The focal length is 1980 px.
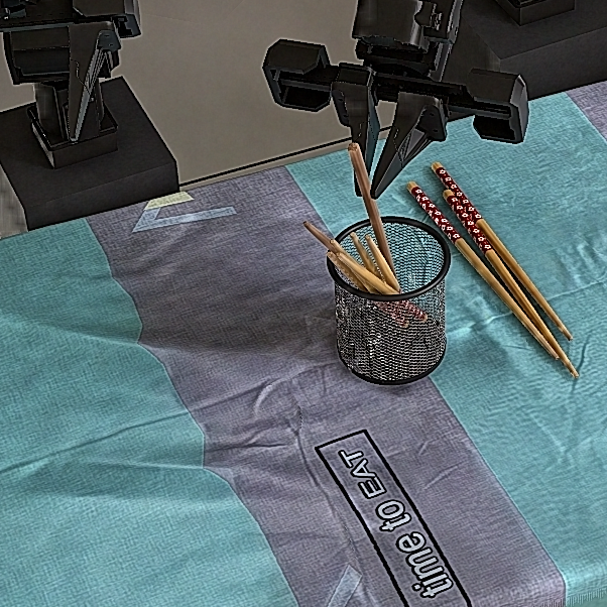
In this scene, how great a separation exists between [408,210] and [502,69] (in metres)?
0.230

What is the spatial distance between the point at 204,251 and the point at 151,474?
9.84 inches

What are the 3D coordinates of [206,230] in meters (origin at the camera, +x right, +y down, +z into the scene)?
(-0.082, -0.061, 1.661)

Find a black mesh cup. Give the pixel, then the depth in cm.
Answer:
(401, 355), 149.6 cm

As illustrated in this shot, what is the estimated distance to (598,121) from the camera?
68.50 inches

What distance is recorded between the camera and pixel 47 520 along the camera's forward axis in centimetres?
143.9

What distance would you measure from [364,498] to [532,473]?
124mm

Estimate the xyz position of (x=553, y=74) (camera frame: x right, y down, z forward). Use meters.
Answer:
(0.235, -0.216, 1.855)

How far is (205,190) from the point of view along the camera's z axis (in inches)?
66.89

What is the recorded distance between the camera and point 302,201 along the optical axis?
168.2 cm

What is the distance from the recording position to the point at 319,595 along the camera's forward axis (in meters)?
1.378

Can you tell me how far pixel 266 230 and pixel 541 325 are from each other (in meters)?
0.256

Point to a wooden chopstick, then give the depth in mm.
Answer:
(538, 321), 1551 mm

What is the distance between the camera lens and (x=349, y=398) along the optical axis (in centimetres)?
151.1

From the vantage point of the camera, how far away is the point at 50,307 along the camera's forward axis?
1.601 meters

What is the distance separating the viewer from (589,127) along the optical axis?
173.5 centimetres
